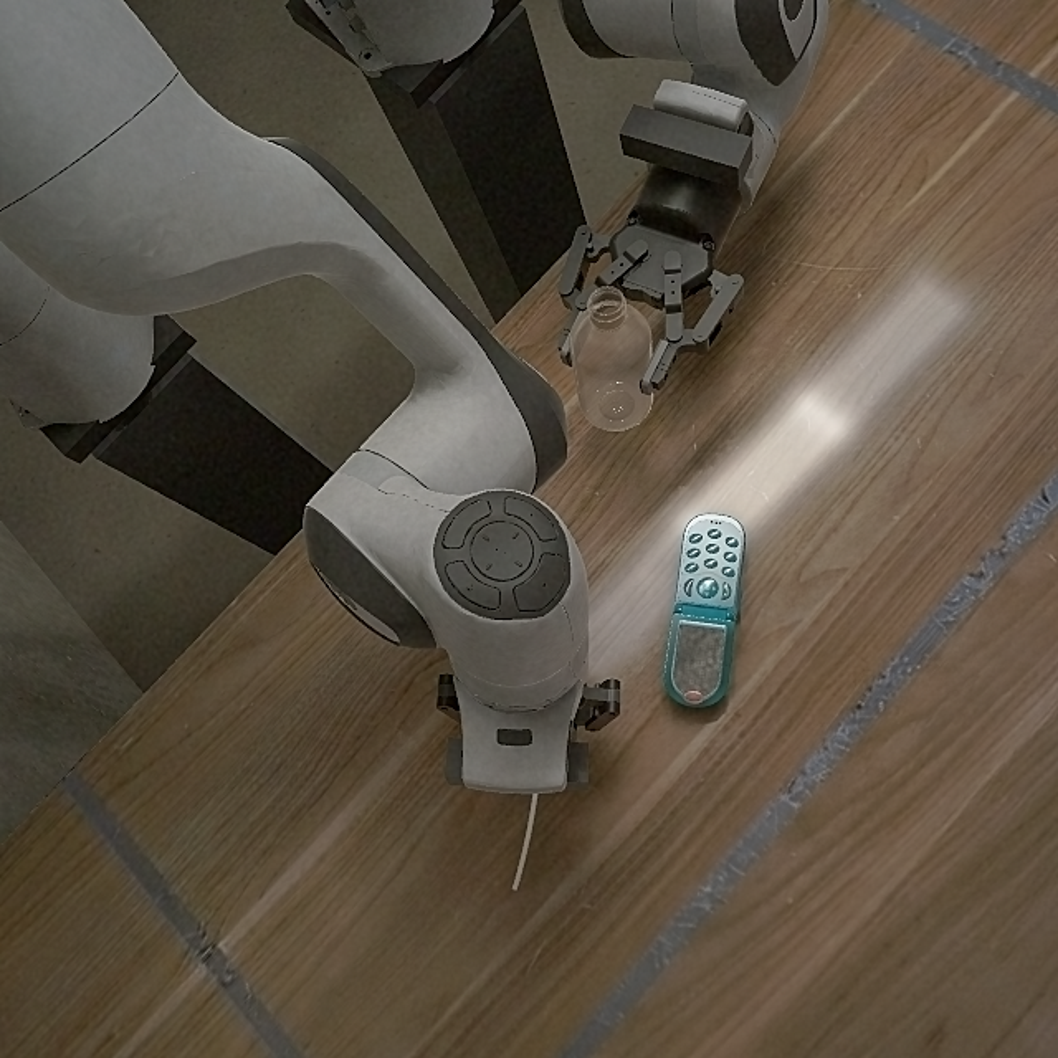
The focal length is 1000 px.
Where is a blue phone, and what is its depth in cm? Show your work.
Position in the image: (708, 629)
Endpoints: (692, 707), (719, 514)
Size in pixels = √((719 − 692)² + (707 − 514)²) = 195 px
True size ≈ 16.0 cm
Distance from the camera = focal length × true size / size in pixels = 1000 × 16.0 / 195 = 82.1 cm
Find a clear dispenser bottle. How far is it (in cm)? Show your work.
Position in the image: (614, 397)
Endpoints: (571, 358), (650, 358)
Size in pixels = 650 − 571 = 79 px
True size ≈ 5.7 cm
Distance from the camera = focal length × true size / size in pixels = 1000 × 5.7 / 79 = 72.2 cm
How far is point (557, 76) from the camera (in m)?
2.06
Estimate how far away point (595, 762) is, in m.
0.81
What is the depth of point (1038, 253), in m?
0.85
